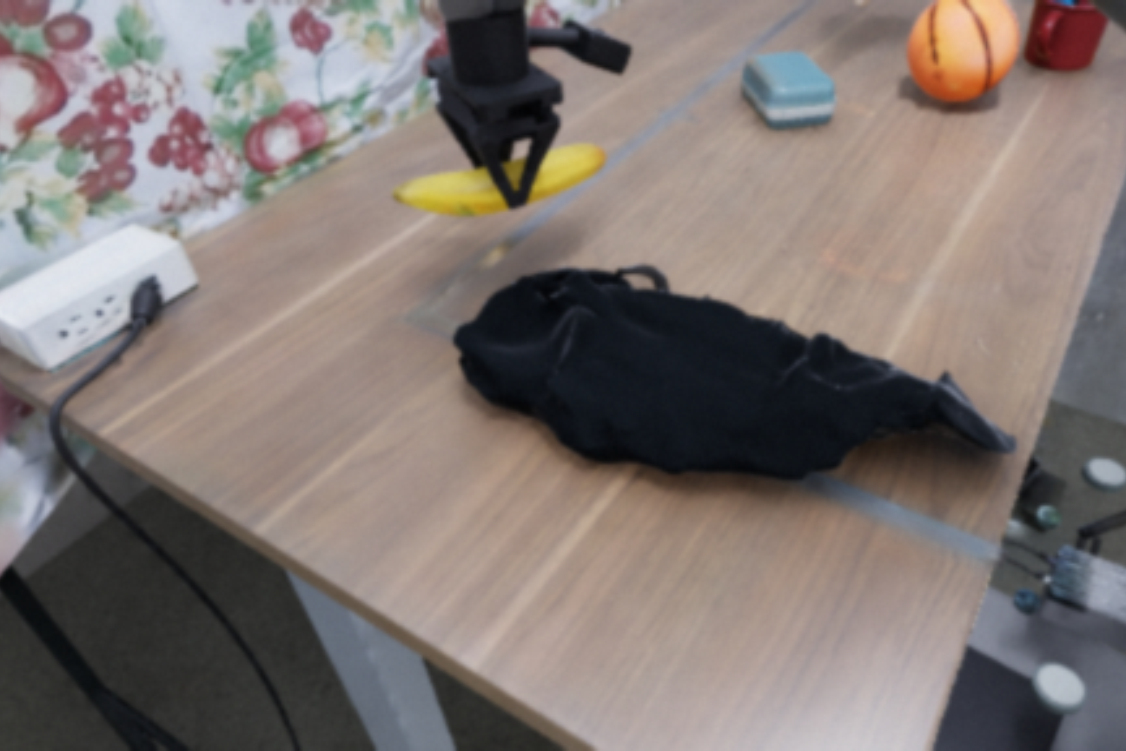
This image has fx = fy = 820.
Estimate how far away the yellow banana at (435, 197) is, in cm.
64.4
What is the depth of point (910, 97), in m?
0.967
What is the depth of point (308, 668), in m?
1.395
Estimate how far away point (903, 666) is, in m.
0.428
